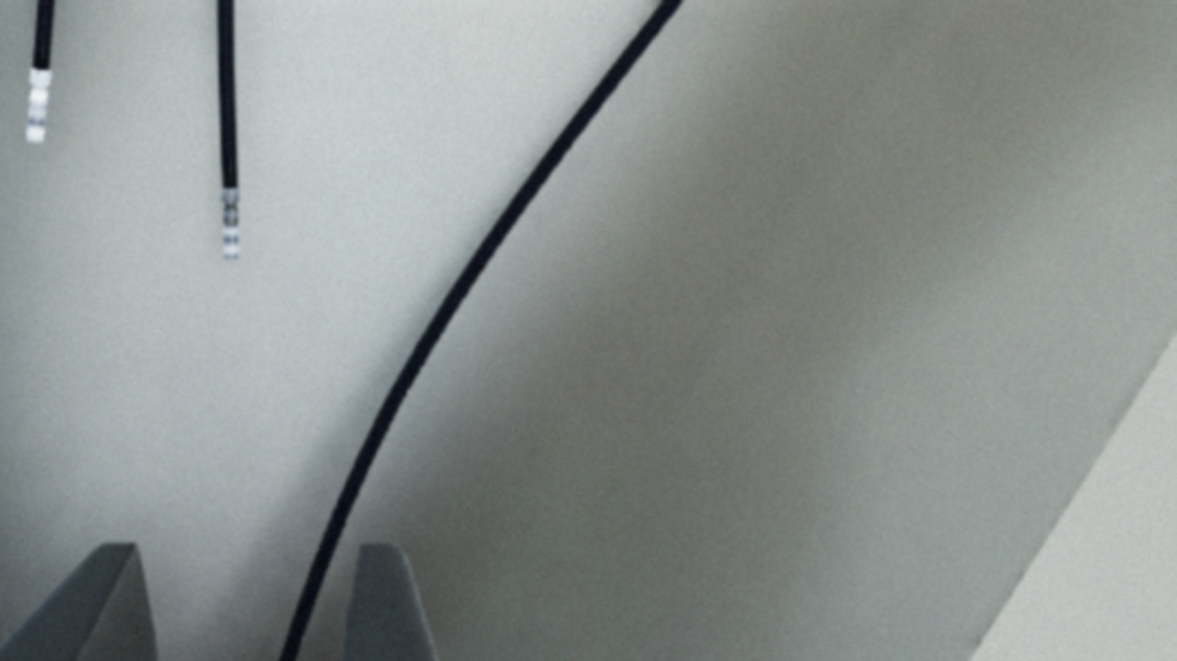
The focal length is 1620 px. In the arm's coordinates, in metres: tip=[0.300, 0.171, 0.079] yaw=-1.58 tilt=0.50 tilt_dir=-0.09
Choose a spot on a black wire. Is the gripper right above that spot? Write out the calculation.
Black wire: pixel (44, 16)
Spot straight below the gripper: (295, 462)
Gap right in the picture ≈ -0.024 m
Gap up in the picture ≈ 0.048 m
Picture right, in the arm's axes = (cos(yaw), sin(yaw)) = (cos(-1.58), sin(-1.58)) = (-0.009, -1.000)
Picture up, in the arm's axes = (-sin(yaw), cos(yaw)) = (1.000, -0.009)
Move = gap right × picture right + gap up × picture up = -0.024 × (-0.009, -1.000) + 0.048 × (1.000, -0.009) = (0.048, 0.024) m
Goal = tip + move = (0.300, 0.171) + (0.048, 0.024) = (0.348, 0.195) m
Distance to move = √(0.048² + 0.024²) = 0.054 m
Lined up (within 0.02 m)? 0.054 ≥ 0.02, so no
